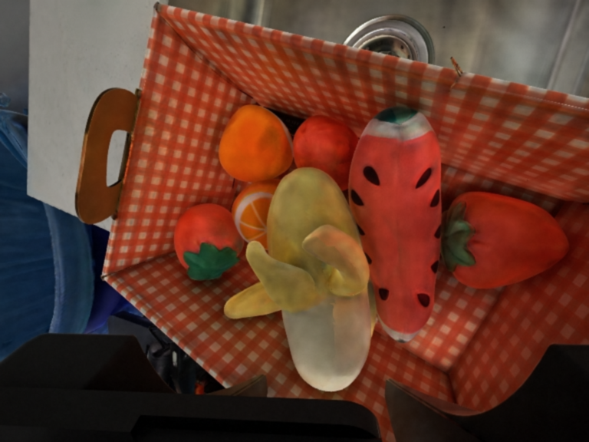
the depth at pixel [90, 150]? I need it in mm.
about 143 mm

For this image, determine the depth of the orange plush fruit @ [240, 155]. I need it in mm.
about 188 mm

Does the camera see the red toy strawberry @ [218, 245] at a greater distance than the toy banana @ [333, 317]?
yes

From the camera's point of view, how much farther is pixel [246, 102] than pixel [255, 66]? I need it in mm.
about 58 mm

Would you say the red toy watermelon slice @ [396, 236] or pixel [173, 89] is farther from the camera?
pixel [173, 89]

Camera-wise, pixel [286, 242] or pixel [322, 240], which is closer?
pixel [322, 240]

How far from the camera would you say pixel [381, 179] is? I need it in mm.
about 140 mm

how far the red toy strawberry @ [218, 245] from the toy banana @ [333, 317]
I need it in mm.
about 92 mm

